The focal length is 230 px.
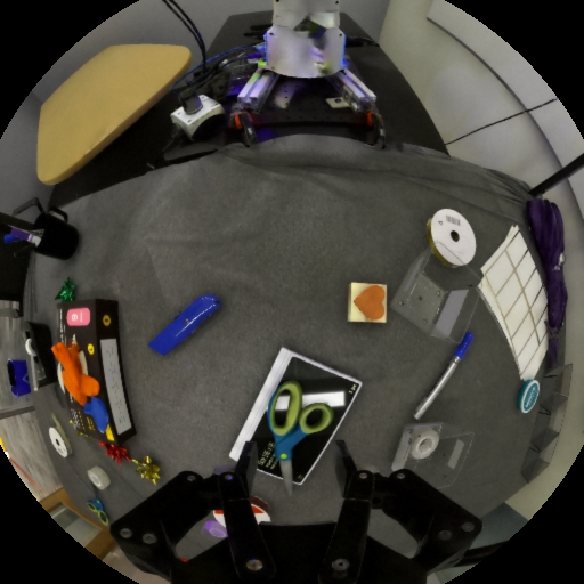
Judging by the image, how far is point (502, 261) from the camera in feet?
1.024

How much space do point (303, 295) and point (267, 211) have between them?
5.44 inches

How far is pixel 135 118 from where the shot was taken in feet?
1.224

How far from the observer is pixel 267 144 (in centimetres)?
32.8

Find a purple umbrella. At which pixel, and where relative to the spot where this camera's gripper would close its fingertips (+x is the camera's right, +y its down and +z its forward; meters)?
(533, 209), offset (0.559, -0.301, 0.156)

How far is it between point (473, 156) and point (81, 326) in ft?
4.241

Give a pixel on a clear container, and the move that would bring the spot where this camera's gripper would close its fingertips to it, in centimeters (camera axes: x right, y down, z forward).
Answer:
(427, 299), offset (20.3, -9.8, 17.3)

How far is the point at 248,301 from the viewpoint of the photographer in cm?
31.1

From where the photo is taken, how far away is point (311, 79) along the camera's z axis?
14.12 inches

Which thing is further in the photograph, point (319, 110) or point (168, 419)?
point (319, 110)

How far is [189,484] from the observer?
0.072 metres

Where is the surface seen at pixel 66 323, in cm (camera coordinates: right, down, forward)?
(-38.3, 5.3, 24.8)

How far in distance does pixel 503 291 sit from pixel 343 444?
431 millimetres

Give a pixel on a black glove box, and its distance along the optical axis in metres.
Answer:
(104, 334), 0.266 metres

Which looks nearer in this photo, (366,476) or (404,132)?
(366,476)

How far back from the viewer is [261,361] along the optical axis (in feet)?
0.985

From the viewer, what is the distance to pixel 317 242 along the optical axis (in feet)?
1.046

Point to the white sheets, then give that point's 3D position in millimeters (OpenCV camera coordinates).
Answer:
(509,303), at (429, 24, 302)

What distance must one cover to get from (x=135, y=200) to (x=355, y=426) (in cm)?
54.2

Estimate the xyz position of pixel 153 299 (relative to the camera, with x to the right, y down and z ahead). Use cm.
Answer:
(-21.8, 1.2, 31.1)

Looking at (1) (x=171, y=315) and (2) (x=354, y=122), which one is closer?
(1) (x=171, y=315)
